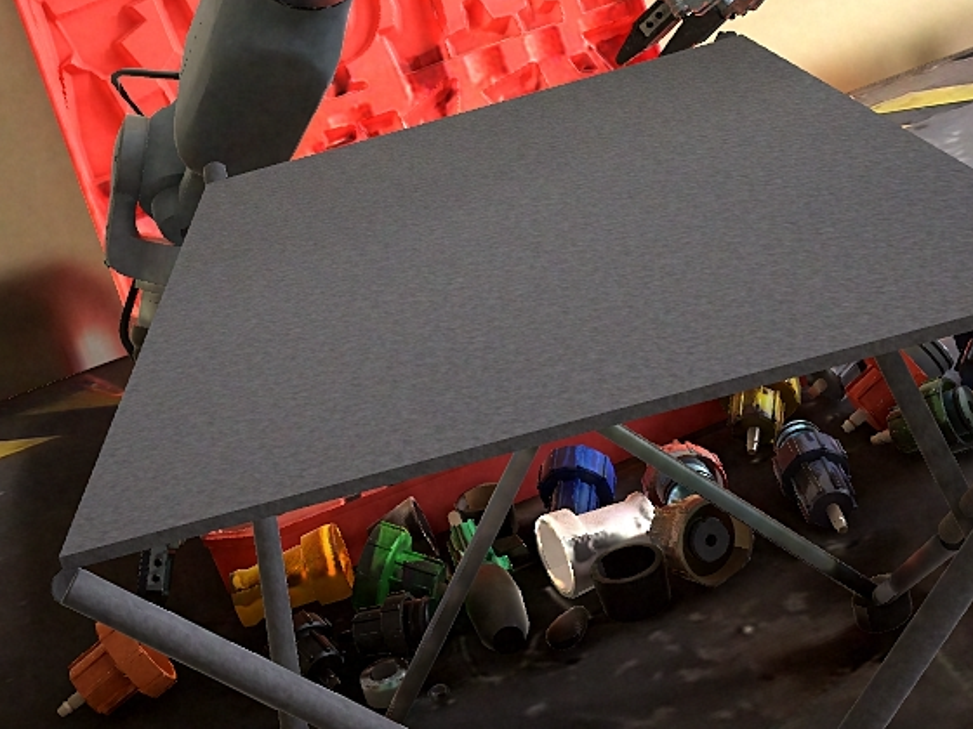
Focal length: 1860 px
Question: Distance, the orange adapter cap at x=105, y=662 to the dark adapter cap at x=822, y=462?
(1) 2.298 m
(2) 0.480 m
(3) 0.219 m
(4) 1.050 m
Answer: (2)

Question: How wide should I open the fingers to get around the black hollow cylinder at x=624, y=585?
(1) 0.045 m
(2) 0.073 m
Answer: (1)

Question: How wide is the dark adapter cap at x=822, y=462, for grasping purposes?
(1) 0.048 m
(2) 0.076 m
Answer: (1)

